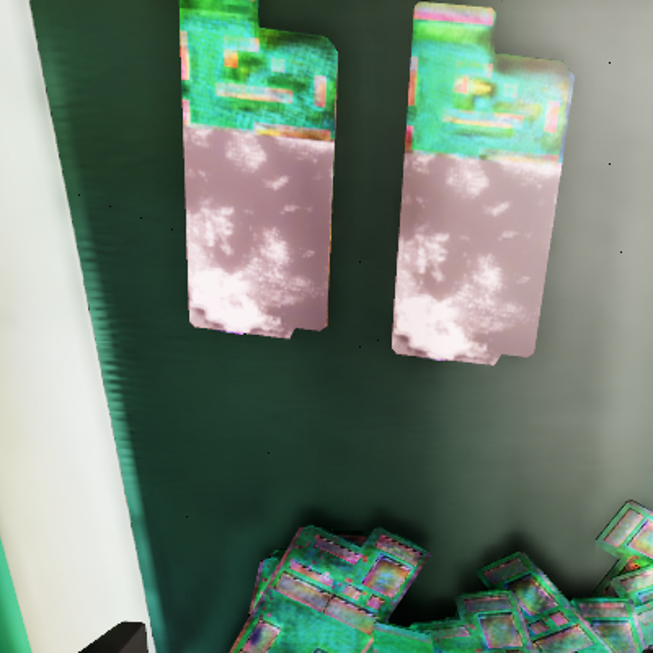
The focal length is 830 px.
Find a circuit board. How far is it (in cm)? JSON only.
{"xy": [513, 110], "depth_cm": 20.1}
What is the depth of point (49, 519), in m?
0.273
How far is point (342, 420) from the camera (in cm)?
24.6
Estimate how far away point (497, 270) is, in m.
0.218
